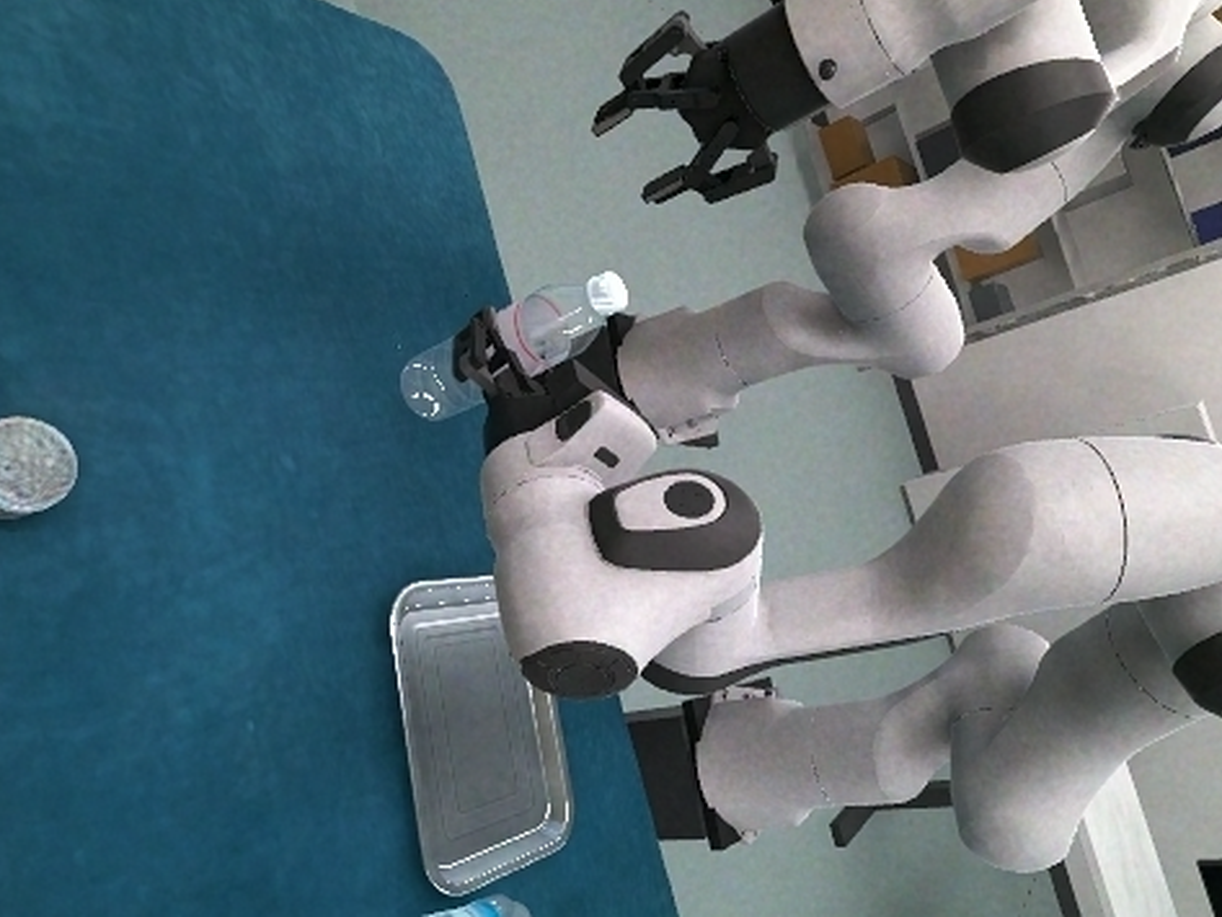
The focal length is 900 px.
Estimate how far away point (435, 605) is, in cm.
82.2
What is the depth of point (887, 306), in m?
0.974
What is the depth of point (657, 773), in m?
1.087
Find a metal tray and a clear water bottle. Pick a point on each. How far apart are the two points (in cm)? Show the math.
Metal tray: pixel (471, 711), depth ≈ 82.1 cm
Clear water bottle: pixel (567, 311), depth ≈ 71.2 cm
Gap across the image ≈ 35.9 cm
Depth gap = 82.1 - 71.2 = 10.9 cm
Total distance = √(gap across the image² + depth gap²) = √(35.9² + 10.9²) = 37.5 cm
